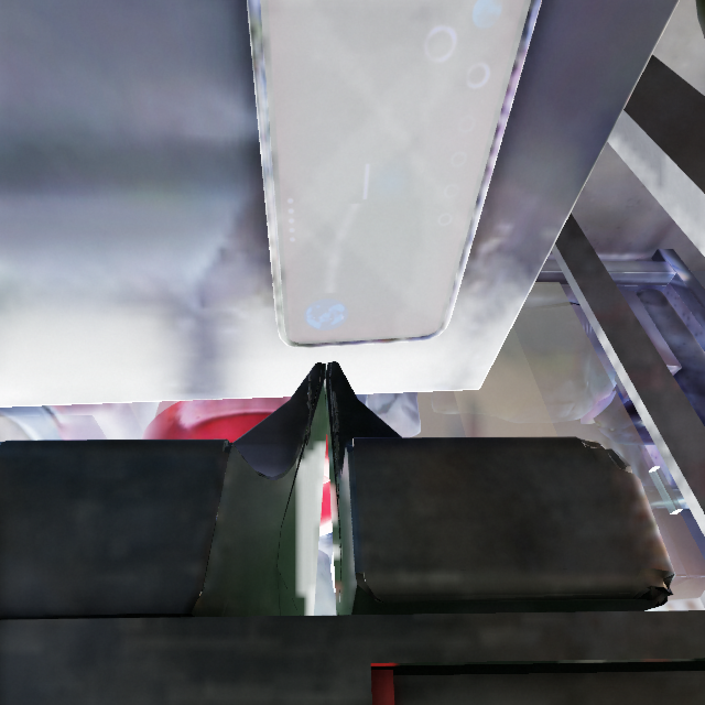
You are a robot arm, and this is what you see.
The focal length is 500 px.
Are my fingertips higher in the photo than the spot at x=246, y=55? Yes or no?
No.

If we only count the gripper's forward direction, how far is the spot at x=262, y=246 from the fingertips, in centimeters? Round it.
6

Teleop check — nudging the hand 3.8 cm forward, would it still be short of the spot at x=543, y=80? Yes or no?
Yes.

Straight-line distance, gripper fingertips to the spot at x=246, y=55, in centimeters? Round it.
9

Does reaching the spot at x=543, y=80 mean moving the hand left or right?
right

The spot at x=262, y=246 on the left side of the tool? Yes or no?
Yes.

